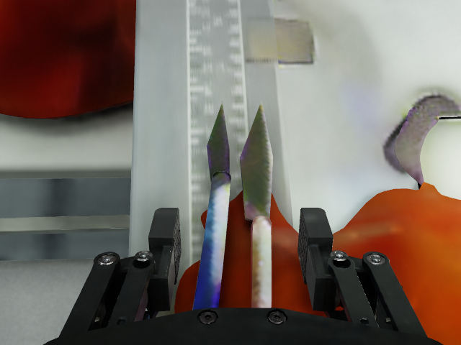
how about point (369, 17), up or down from the gripper axis in the gripper cam? Move the hand up.
From the tips of the fingers, how far forward along the approach axis is point (369, 17)? Looks like 9.5 centimeters.
Okay so which is closer to the fingers, point (393, 5) or point (440, 172)? My pick is point (440, 172).
The gripper must shift which way to line up with point (369, 17), left or right? Confirmed: right.
